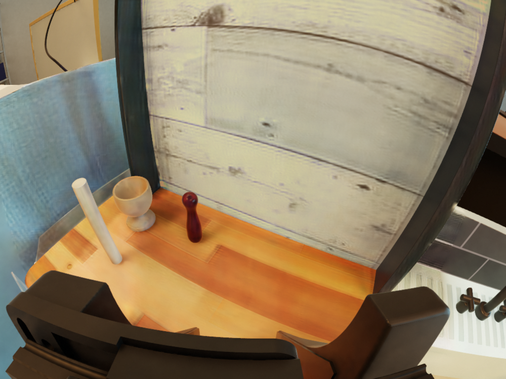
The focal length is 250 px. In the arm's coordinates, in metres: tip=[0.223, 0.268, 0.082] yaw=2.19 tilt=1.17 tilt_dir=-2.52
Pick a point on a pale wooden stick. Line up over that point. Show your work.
Pale wooden stick: pixel (82, 197)
Going straight down, the gripper lands at: (236, 358)
Error right in the image ≈ -0.145 m
Error up in the image ≈ 0.088 m
Image right, in the arm's axes = (cos(yaw), sin(yaw)) = (cos(2.19), sin(2.19)) = (-0.580, 0.814)
Image up, in the arm's axes = (-sin(yaw), cos(yaw)) = (-0.814, -0.580)
Move = error right * image right + error up * image up = -0.145 * (-0.580, 0.814) + 0.088 * (-0.814, -0.580) = (0.012, -0.169) m
Goal = tip + move = (0.223, 0.268) + (0.012, -0.169) = (0.235, 0.099) m
Length of the move = sqrt(0.012^2 + (-0.169)^2) = 0.169 m
Lined up to begin with (within 0.02 m)? 0.169 >= 0.02, so no
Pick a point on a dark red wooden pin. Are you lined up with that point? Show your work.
Dark red wooden pin: pixel (191, 205)
Going straight down, the gripper lands at: (236, 358)
Error right in the image ≈ -0.053 m
Error up in the image ≈ 0.132 m
Image right, in the arm's axes = (cos(yaw), sin(yaw)) = (cos(2.19), sin(2.19)) = (-0.580, 0.814)
Image up, in the arm's axes = (-sin(yaw), cos(yaw)) = (-0.814, -0.580)
Move = error right * image right + error up * image up = -0.053 * (-0.580, 0.814) + 0.132 * (-0.814, -0.580) = (-0.077, -0.120) m
Goal = tip + move = (0.223, 0.268) + (-0.077, -0.120) = (0.146, 0.148) m
Length of the move = sqrt((-0.077)^2 + (-0.120)^2) = 0.143 m
Lined up (within 0.02 m)? 0.143 >= 0.02, so no
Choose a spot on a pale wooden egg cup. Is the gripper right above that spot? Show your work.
Pale wooden egg cup: pixel (137, 210)
Going straight down, the gripper lands at: (236, 358)
Error right in the image ≈ -0.123 m
Error up in the image ≈ 0.141 m
Image right, in the arm's axes = (cos(yaw), sin(yaw)) = (cos(2.19), sin(2.19)) = (-0.580, 0.814)
Image up, in the arm's axes = (-sin(yaw), cos(yaw)) = (-0.814, -0.580)
Move = error right * image right + error up * image up = -0.123 * (-0.580, 0.814) + 0.141 * (-0.814, -0.580) = (-0.043, -0.182) m
Goal = tip + move = (0.223, 0.268) + (-0.043, -0.182) = (0.180, 0.086) m
Length of the move = sqrt((-0.043)^2 + (-0.182)^2) = 0.187 m
Lined up (within 0.02 m)? 0.187 >= 0.02, so no
